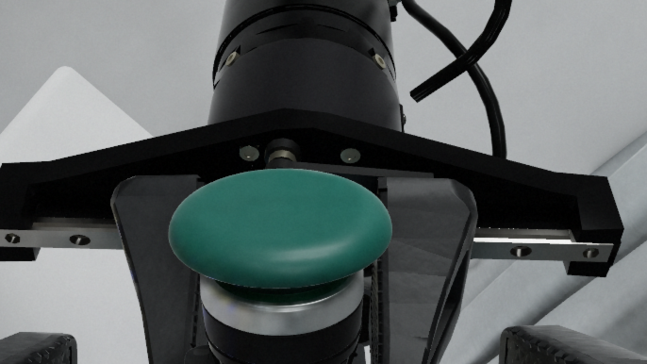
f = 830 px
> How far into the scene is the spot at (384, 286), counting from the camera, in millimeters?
182 millimeters
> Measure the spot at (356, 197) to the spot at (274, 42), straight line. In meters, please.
0.10 meters
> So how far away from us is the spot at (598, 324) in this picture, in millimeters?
658 millimeters
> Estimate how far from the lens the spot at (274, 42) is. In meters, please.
0.23 meters
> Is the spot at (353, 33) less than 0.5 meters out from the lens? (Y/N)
Y
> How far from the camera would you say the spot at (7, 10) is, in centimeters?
80 centimeters
